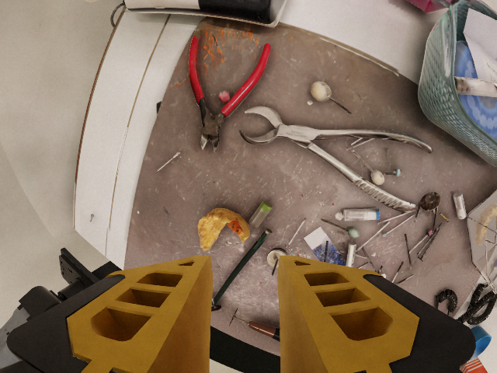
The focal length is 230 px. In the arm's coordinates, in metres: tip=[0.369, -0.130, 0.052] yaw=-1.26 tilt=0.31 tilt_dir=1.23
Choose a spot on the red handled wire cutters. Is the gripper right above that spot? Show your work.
Red handled wire cutters: at (210, 120)
Going straight down, the gripper lands at: (283, 189)
Offset right in the picture ≈ -0.074 m
Offset up in the picture ≈ 0.070 m
Picture right, in the arm's axes = (cos(yaw), sin(yaw)) = (cos(-1.26), sin(-1.26)) = (0.306, -0.952)
Picture up, in the arm's axes = (-sin(yaw), cos(yaw)) = (0.952, 0.306)
Move = offset right * picture right + offset up * picture up = -0.074 * (0.306, -0.952) + 0.070 * (0.952, 0.306) = (0.044, 0.092) m
Goal = tip + move = (0.369, -0.130) + (0.044, 0.092) = (0.413, -0.038) m
Distance to move = sqrt(0.044^2 + 0.092^2) = 0.102 m
Lined up (within 0.02 m)? 0.102 >= 0.02, so no
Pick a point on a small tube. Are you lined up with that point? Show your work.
Small tube: at (256, 219)
Going straight down, the gripper lands at: (283, 189)
Offset right in the picture ≈ -0.025 m
Offset up in the picture ≈ -0.030 m
Picture right, in the arm's axes = (cos(yaw), sin(yaw)) = (cos(-1.26), sin(-1.26)) = (0.306, -0.952)
Picture up, in the arm's axes = (-sin(yaw), cos(yaw)) = (0.952, 0.306)
Move = offset right * picture right + offset up * picture up = -0.025 * (0.306, -0.952) + (-0.030) * (0.952, 0.306) = (-0.036, 0.015) m
Goal = tip + move = (0.369, -0.130) + (-0.036, 0.015) = (0.333, -0.115) m
Distance to move = sqrt((-0.036)^2 + 0.015^2) = 0.039 m
Lined up (within 0.02 m)? 0.039 >= 0.02, so no
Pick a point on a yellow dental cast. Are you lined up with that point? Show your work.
Yellow dental cast: at (210, 234)
Going straight down, the gripper lands at: (283, 189)
Offset right in the picture ≈ -0.075 m
Offset up in the picture ≈ -0.050 m
Picture right, in the arm's axes = (cos(yaw), sin(yaw)) = (cos(-1.26), sin(-1.26)) = (0.306, -0.952)
Picture up, in the arm's axes = (-sin(yaw), cos(yaw)) = (0.952, 0.306)
Move = offset right * picture right + offset up * picture up = -0.075 * (0.306, -0.952) + (-0.050) * (0.952, 0.306) = (-0.071, 0.056) m
Goal = tip + move = (0.369, -0.130) + (-0.071, 0.056) = (0.298, -0.074) m
Distance to move = sqrt((-0.071)^2 + 0.056^2) = 0.090 m
Lined up (within 0.02 m)? 0.090 >= 0.02, so no
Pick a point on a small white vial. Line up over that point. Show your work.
Small white vial: at (460, 215)
Going straight down, the gripper lands at: (283, 189)
Offset right in the picture ≈ 0.205 m
Offset up in the picture ≈ -0.019 m
Picture right, in the arm's axes = (cos(yaw), sin(yaw)) = (cos(-1.26), sin(-1.26)) = (0.306, -0.952)
Picture up, in the arm's axes = (-sin(yaw), cos(yaw)) = (0.952, 0.306)
Move = offset right * picture right + offset up * picture up = 0.205 * (0.306, -0.952) + (-0.019) * (0.952, 0.306) = (0.045, -0.201) m
Goal = tip + move = (0.369, -0.130) + (0.045, -0.201) = (0.414, -0.331) m
Distance to move = sqrt(0.045^2 + (-0.201)^2) = 0.206 m
Already lined up (within 0.02 m)? 0.206 >= 0.02, so no
